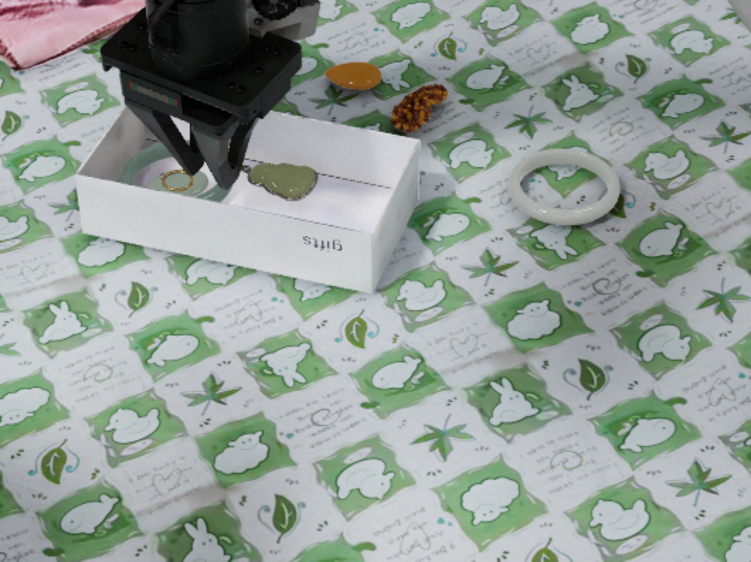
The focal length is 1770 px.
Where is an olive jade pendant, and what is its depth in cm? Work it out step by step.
Location: (274, 174)
Opposite edges: (246, 176), (315, 186)
Span in the image = √((315 − 246)² + (186 − 176)²) = 70 px
True span ≈ 4.4 cm
Depth = focal length × true span / span in the image = 1770 × 4.4 / 70 = 111.3 cm
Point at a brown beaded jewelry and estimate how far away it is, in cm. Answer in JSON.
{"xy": [410, 113], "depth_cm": 115.7}
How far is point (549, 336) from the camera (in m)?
1.026
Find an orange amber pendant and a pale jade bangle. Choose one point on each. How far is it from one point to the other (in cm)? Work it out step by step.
Orange amber pendant: pixel (370, 75), depth ≈ 119.6 cm
Pale jade bangle: pixel (515, 177), depth ≈ 111.1 cm
Gap in the image plane ≈ 11.8 cm
Depth gap = 119.6 − 111.1 = 8.5 cm
Total distance = √(gap in the image plane² + depth gap²) = √(11.8² + 8.5²) = 14.5 cm
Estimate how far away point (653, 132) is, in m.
1.163
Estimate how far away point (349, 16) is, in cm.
126.8
